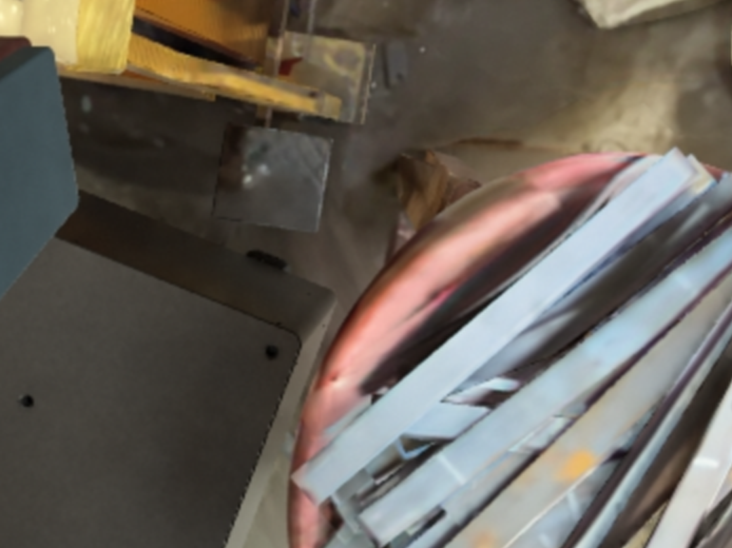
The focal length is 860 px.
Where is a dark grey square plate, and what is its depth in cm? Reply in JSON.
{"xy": [294, 175], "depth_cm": 89.6}
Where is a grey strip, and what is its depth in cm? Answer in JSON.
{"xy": [663, 540], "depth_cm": 44.6}
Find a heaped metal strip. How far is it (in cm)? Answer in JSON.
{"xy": [501, 428], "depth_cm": 45.9}
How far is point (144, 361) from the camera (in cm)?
65.6
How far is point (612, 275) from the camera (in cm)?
46.2
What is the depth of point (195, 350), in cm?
65.3
